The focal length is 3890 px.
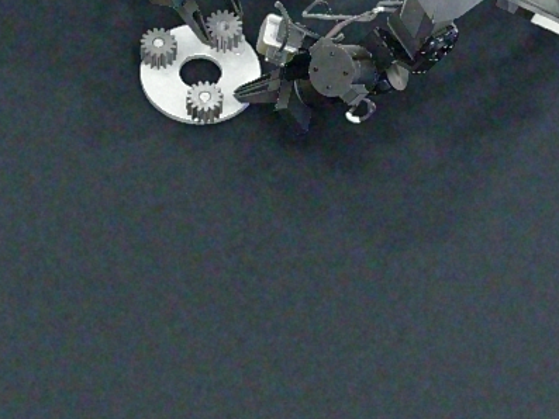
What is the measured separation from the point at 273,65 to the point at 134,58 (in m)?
0.161

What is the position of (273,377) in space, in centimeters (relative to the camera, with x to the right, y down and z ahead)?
(-0.6, 18.3, 424.0)

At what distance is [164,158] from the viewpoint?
439.9 cm

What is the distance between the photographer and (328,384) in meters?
4.237

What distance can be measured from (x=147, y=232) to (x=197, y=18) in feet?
0.833

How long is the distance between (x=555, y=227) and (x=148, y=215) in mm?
456

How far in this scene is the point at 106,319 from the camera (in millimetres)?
4274

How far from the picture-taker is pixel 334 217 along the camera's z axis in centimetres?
436.2

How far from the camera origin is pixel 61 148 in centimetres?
440.2

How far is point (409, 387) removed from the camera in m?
4.239

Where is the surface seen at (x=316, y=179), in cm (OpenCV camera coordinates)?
(4.1, -3.4, 439.0)

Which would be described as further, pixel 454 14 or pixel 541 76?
pixel 541 76

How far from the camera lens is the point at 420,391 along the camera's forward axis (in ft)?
13.899

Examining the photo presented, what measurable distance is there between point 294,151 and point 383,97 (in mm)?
128

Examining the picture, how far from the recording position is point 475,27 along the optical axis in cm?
451.8
